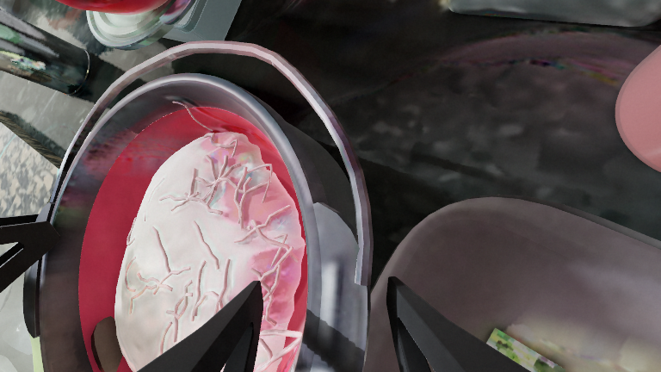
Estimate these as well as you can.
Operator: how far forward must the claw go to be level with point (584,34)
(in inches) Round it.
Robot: about 4 inches
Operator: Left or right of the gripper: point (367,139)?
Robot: right
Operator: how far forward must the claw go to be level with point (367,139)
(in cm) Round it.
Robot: about 13 centimetres
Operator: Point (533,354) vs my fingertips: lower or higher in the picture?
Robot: lower
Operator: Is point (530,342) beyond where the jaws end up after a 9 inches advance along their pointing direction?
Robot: nope
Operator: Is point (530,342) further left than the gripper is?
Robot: nope
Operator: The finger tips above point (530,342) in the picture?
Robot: yep
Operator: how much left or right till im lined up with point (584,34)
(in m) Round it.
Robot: 0.17 metres right
